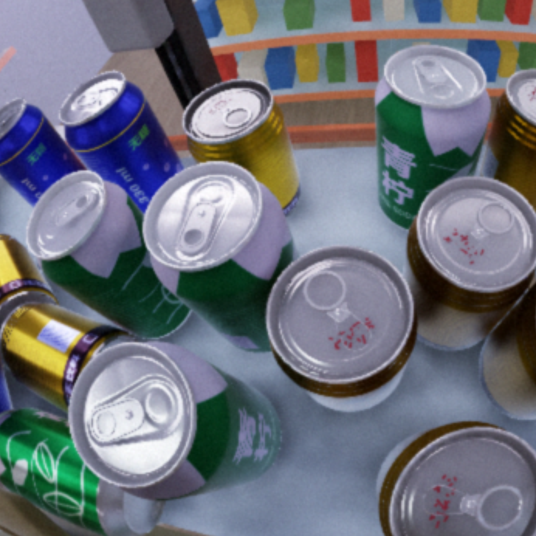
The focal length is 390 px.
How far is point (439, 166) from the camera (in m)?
0.198
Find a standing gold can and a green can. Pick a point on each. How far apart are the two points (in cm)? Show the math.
Standing gold can: pixel (321, 338), depth ≈ 14.7 cm
Green can: pixel (237, 248), depth ≈ 14.4 cm
Gap in the image plane ≈ 4.8 cm
Depth gap = 14.7 − 14.4 = 0.3 cm
Distance = √(gap in the image plane² + depth gap²) = √(4.8² + 0.3²) = 4.8 cm
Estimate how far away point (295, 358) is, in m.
0.146
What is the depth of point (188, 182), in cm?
17.6
